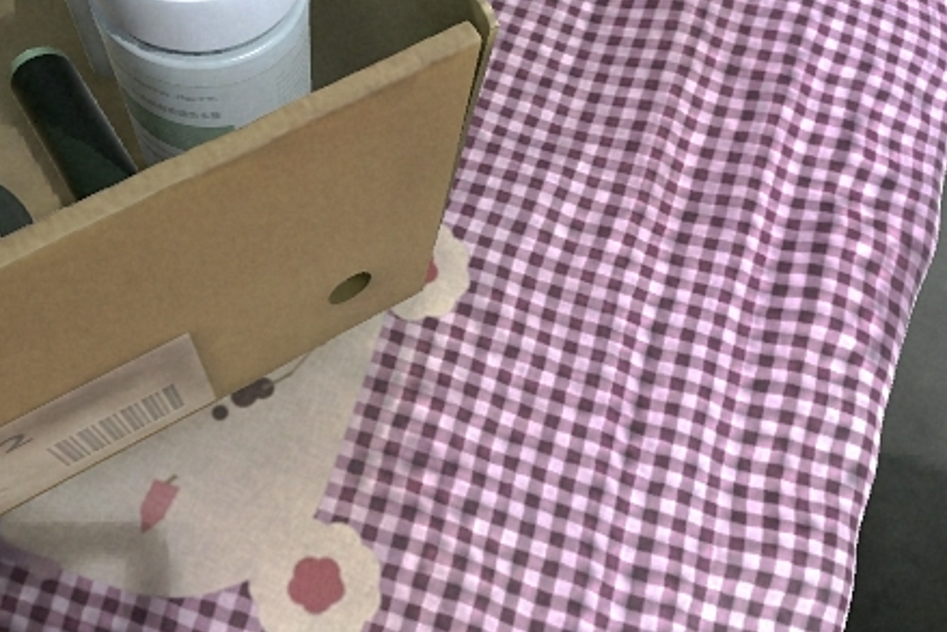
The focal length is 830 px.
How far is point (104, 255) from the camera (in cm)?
15.2
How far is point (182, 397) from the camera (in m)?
0.231
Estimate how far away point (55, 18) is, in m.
0.281
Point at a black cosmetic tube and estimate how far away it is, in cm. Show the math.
Location: (39, 83)
Edges: (15, 98), (75, 67)
Size in the image = √((75 − 15)² + (98 − 67)²) = 68 px
True size ≈ 2.0 cm
Depth = focal length × true size ÷ size in the image = 830 × 2.0 ÷ 68 = 24.4 cm
